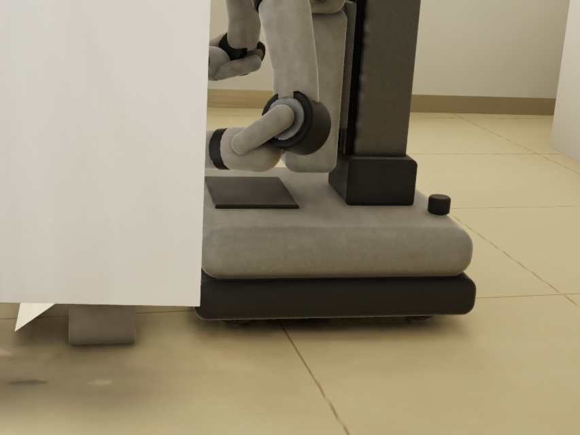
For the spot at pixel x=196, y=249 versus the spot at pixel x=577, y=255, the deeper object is the spot at pixel x=577, y=255.
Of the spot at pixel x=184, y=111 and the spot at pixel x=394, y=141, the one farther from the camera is the spot at pixel x=394, y=141.
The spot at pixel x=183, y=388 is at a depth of 142 centimetres.
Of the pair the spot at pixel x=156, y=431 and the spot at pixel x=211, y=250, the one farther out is the spot at pixel x=211, y=250.
